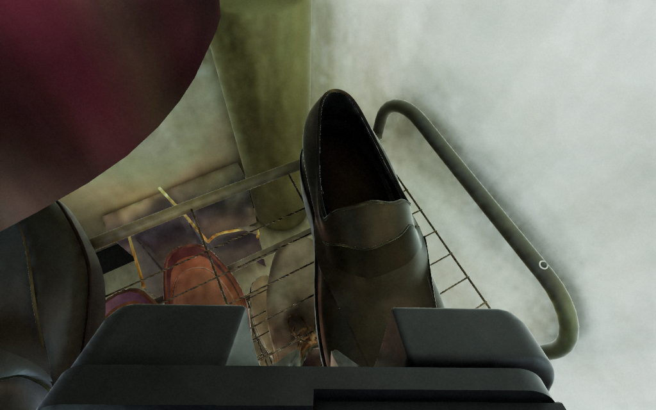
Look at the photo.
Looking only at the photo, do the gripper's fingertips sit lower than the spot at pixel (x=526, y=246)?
Yes.
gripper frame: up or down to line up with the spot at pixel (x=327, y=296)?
In the gripper's own frame, pointing straight at the spot at pixel (x=327, y=296) requires the gripper to move down.
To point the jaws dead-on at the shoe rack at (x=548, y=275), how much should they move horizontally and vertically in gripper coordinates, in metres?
Move 0.175 m to the right and 0.044 m down.
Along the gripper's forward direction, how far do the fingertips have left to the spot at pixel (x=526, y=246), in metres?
0.128 m or so.
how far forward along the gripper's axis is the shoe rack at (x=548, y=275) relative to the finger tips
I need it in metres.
Still 0.109 m.
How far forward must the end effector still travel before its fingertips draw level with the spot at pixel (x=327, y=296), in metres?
About 0.113 m, forward only.
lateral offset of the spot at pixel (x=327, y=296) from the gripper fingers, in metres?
Approximately 0.007 m to the right.
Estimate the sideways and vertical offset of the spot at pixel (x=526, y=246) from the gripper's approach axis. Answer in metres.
The alignment correction needed for the spot at pixel (x=526, y=246) in gripper coordinates is 0.164 m to the right and 0.031 m down.
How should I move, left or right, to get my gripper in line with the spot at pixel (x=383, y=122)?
Confirmed: right.
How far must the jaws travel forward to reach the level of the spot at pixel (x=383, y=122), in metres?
Around 0.303 m to go.
